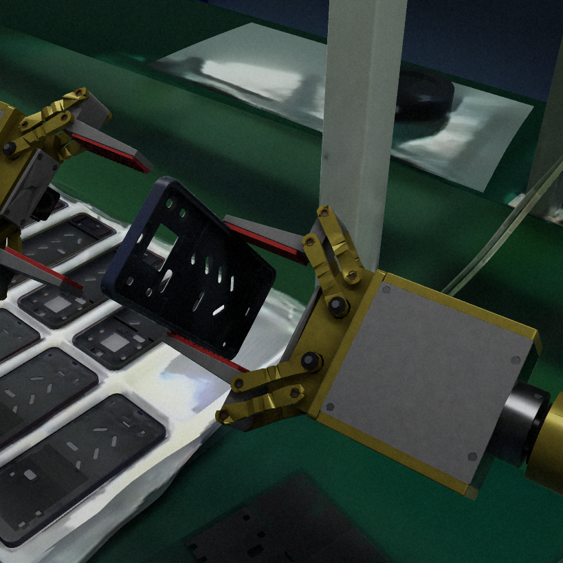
> I want the depth gap: how far behind pixel (225, 336) is pixel (86, 516) (inches)?
roughly 3.4 inches
> distance camera pixel (360, 168)
Give it in inches.
roughly 24.5 inches
> Depth estimate for pixel (355, 538), please. Give it in inches.
roughly 24.8 inches
> depth check: pixel (520, 561) vs pixel (295, 240), which is farther
pixel (520, 561)
> Depth reading at pixel (196, 556) (inches)?
roughly 24.2 inches
